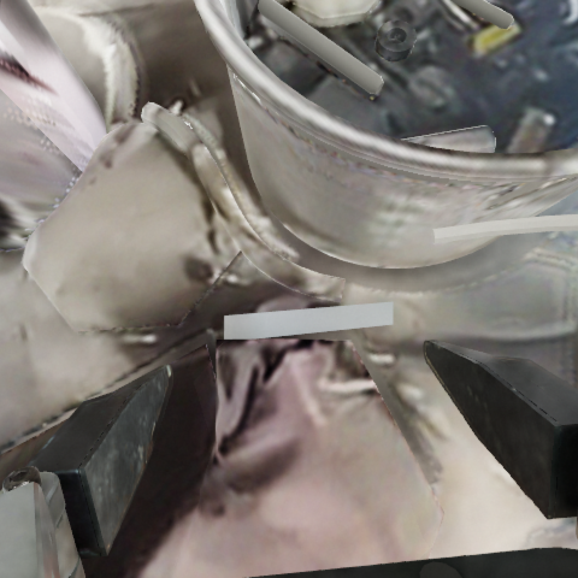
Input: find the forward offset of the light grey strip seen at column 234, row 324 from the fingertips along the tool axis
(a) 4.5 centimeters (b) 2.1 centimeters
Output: a
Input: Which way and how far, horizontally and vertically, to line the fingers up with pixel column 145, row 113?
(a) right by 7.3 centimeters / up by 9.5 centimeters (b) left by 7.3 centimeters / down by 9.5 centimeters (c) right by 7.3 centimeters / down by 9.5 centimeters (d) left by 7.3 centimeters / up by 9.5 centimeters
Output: d
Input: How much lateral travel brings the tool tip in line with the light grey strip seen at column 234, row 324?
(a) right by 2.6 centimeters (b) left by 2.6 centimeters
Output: b
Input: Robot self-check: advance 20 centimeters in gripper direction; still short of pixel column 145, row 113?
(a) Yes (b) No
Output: b
